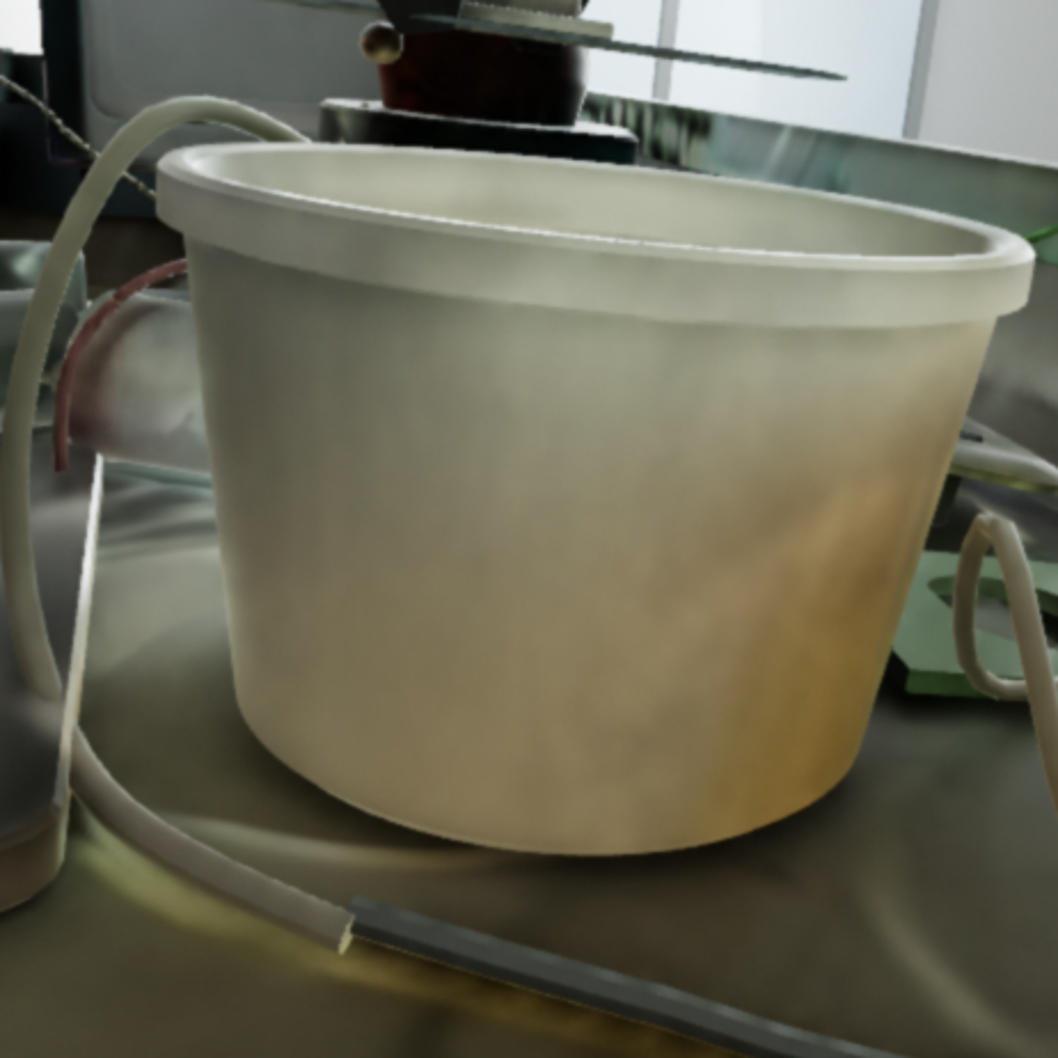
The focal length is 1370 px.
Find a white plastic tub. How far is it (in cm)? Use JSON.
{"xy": [445, 365], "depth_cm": 14.5}
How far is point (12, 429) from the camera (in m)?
0.200
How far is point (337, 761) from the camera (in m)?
0.171
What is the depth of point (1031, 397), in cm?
38.9
